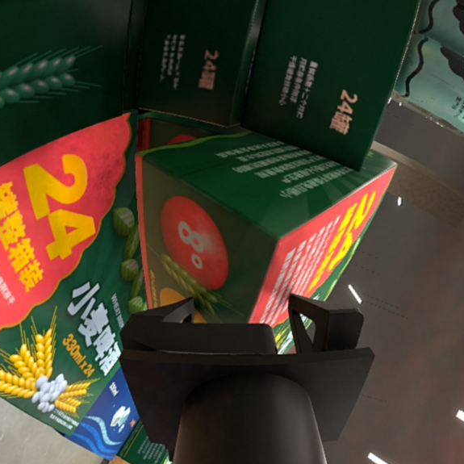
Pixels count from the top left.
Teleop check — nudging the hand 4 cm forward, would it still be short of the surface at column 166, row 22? Yes
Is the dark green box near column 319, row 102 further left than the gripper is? No
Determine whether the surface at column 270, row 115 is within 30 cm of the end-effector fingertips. Yes
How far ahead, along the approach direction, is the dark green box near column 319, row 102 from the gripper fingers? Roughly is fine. 5 cm
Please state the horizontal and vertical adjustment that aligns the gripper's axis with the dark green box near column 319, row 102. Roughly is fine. Right 6 cm, then up 16 cm
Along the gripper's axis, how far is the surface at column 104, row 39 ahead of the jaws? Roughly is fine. 2 cm
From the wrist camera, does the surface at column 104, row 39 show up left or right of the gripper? Left
